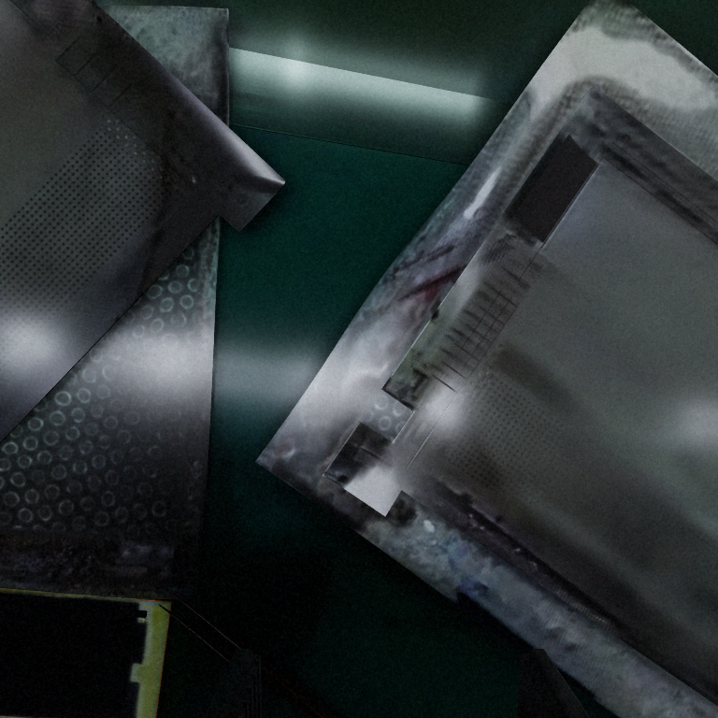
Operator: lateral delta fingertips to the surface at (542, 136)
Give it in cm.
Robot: right: 8.1 cm
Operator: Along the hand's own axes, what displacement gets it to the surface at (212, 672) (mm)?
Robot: left: 85 mm / down: 75 mm / forward: 78 mm
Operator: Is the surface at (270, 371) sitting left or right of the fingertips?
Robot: left
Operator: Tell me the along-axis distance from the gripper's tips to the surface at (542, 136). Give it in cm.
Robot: 8.7 cm
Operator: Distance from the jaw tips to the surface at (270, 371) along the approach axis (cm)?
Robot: 9.1 cm
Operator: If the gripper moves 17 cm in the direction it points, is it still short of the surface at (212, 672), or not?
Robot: no
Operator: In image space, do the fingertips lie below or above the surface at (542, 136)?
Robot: below
